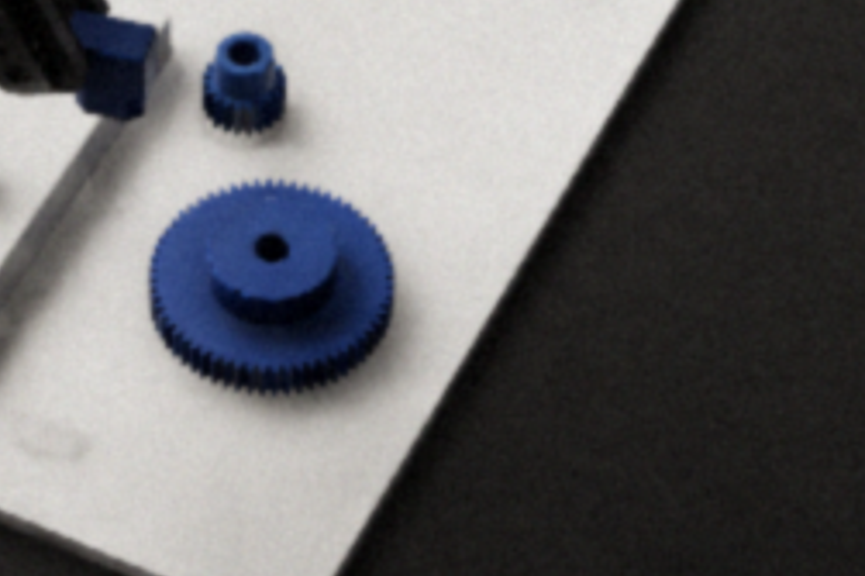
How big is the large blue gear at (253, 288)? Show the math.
Real span ≈ 6.1 cm
Edges: (149, 288), (392, 288)
Apparent span = 392 − 149 = 243 px
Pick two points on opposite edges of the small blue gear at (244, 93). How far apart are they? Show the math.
Real span ≈ 2.6 cm
Edges: (244, 31), (244, 130)
Apparent span = 130 − 31 = 99 px
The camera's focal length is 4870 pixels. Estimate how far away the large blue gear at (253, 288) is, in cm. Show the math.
Distance = focal length × real span / apparent span = 4870 × 6.1 / 243 = 122.3 cm
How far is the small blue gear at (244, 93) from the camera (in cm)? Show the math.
Distance = focal length × real span / apparent span = 4870 × 2.6 / 99 = 127.9 cm
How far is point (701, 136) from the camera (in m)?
1.290
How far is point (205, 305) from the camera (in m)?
1.227
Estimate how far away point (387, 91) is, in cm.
128.6
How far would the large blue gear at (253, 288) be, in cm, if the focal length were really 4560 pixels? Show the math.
Distance = focal length × real span / apparent span = 4560 × 6.1 / 243 = 114.5 cm
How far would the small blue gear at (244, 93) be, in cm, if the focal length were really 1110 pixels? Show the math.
Distance = focal length × real span / apparent span = 1110 × 2.6 / 99 = 29.2 cm
